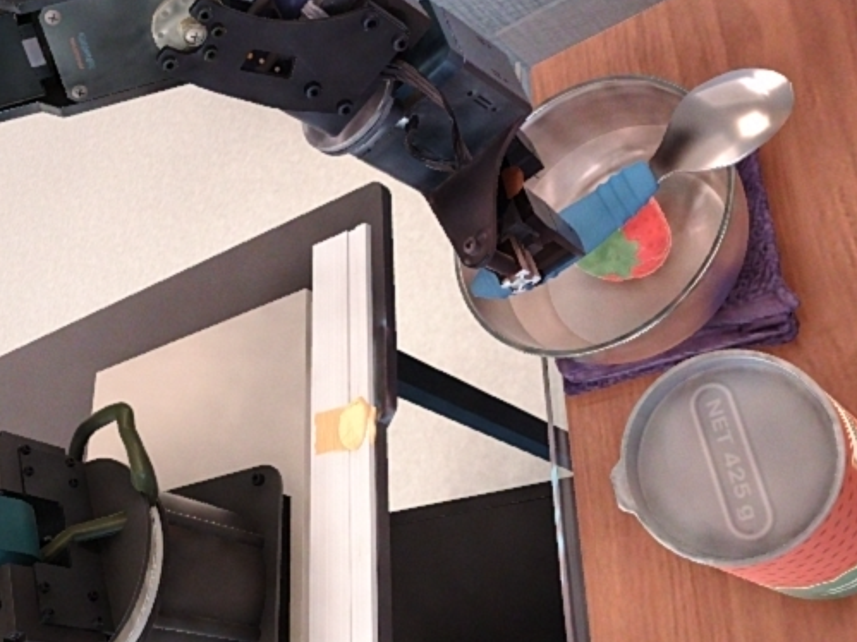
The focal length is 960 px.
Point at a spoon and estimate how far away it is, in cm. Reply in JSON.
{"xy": [754, 117], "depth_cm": 32.8}
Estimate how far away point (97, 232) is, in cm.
221.7
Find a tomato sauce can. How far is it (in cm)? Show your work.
Pixel: (766, 440)
Edge pixels: (723, 571), (797, 367)
Size in pixels = sqrt((797 - 723)^2 + (571 - 367)^2) = 217 px
Actual size: about 6.3 cm
Depth = focal length * actual size / size in pixels = 960 * 6.3 / 217 = 27.9 cm
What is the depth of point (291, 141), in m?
1.824
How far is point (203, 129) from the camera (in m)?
2.048
